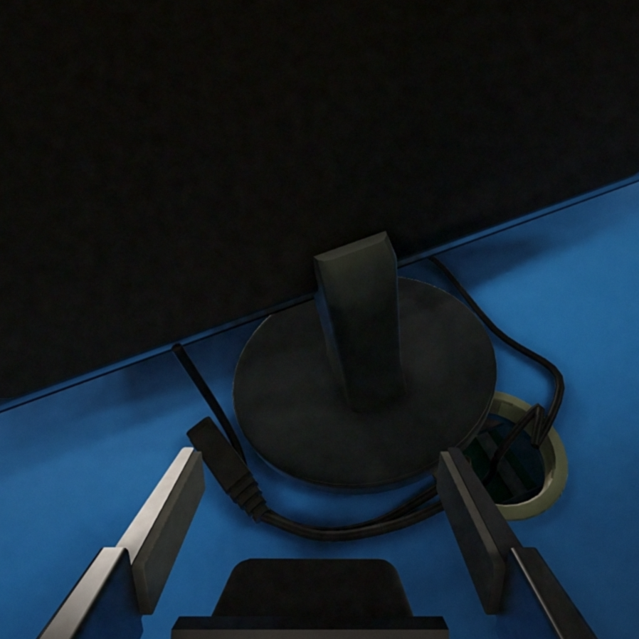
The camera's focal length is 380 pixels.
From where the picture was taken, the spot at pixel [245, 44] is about 9.5 centimeters away.
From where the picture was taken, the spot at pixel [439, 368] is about 22.7 centimeters away.
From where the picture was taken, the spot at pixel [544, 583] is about 8.6 centimeters away.
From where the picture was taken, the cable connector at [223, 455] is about 20.7 centimeters away.
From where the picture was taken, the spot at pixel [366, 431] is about 20.9 centimeters away.
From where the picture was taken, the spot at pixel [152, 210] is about 11.7 centimeters away.
